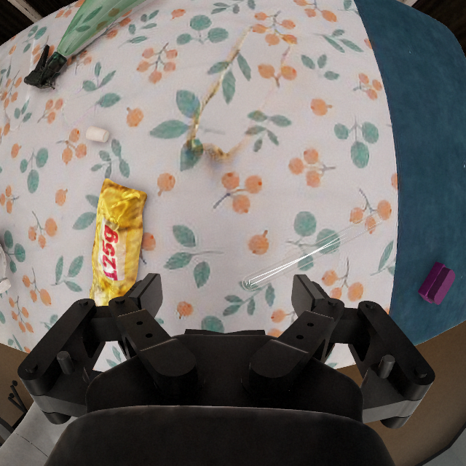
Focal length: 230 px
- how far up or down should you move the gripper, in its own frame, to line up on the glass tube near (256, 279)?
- down 4.2 centimeters
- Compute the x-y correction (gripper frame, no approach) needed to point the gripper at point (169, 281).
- left 7.6 centimeters / down 5.5 centimeters
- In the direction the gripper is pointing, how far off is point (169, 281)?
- 12.7 centimeters
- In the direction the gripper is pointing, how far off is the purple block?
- 10.0 centimeters
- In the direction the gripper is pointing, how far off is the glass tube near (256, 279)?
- 10.7 centimeters
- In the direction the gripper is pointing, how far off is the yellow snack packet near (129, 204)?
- 11.4 centimeters
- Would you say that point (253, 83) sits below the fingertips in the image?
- no
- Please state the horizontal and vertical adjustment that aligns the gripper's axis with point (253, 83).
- right 3.2 centimeters / up 19.8 centimeters
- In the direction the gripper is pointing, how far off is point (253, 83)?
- 14.7 centimeters
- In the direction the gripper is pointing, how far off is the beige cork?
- 12.5 centimeters
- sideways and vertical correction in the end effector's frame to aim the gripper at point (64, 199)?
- left 23.3 centimeters / up 5.5 centimeters
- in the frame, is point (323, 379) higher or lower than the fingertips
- lower
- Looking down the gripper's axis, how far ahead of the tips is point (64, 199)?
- 13.5 centimeters
